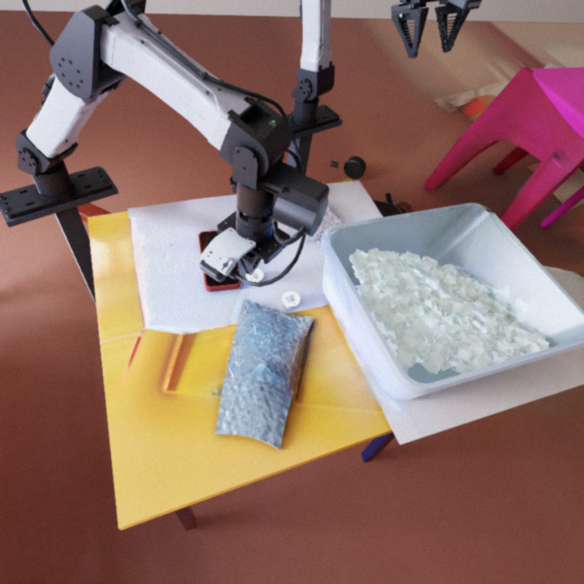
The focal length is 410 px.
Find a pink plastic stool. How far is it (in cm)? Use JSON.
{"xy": [518, 119], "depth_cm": 140.6}
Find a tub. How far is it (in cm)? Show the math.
Pixel: (474, 318)
Edges: (341, 321), (538, 261)
Apparent size = √((538 − 341)² + (321 − 261)²) = 206 px
Physical size ≈ 34.1 cm
Depth = focal length × physical size / apparent size = 410 × 34.1 / 206 = 67.9 cm
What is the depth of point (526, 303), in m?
0.686
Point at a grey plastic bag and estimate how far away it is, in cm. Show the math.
Pixel: (265, 370)
Edges: (226, 365), (295, 383)
Apparent size = √((295 − 226)² + (383 − 365)²) = 71 px
Physical size ≈ 10.8 cm
Depth = focal length × physical size / apparent size = 410 × 10.8 / 71 = 62.4 cm
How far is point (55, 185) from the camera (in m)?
0.787
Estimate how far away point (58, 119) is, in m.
0.635
